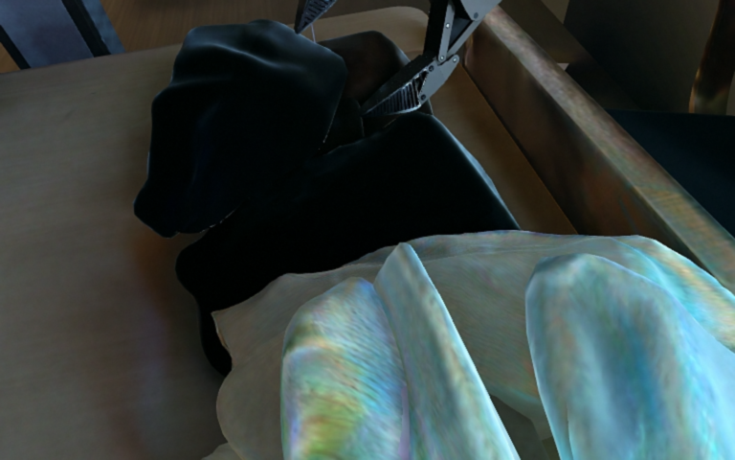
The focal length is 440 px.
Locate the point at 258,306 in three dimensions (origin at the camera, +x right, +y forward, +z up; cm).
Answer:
(-6.6, 26.6, -4.6)

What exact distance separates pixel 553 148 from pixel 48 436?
1.398ft

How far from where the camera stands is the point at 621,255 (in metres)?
0.21

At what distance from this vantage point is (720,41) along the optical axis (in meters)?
0.69

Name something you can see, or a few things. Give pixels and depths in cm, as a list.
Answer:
- black cloth (232,114): 30.7 cm

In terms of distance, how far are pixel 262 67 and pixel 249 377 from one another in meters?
0.24

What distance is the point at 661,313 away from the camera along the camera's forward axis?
0.15 meters

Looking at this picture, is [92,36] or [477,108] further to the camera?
[92,36]

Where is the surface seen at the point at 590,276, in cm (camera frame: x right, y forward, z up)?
(8.3, 16.3, -1.7)

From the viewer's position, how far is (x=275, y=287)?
26.9 centimetres

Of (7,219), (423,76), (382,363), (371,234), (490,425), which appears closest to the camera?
(490,425)

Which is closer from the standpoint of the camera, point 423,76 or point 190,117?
point 190,117

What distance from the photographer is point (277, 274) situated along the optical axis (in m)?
0.29

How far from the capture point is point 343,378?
13.3cm

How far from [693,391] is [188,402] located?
0.892ft

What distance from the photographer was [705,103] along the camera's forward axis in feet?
2.48

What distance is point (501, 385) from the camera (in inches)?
7.33

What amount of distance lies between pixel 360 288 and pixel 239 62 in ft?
0.79
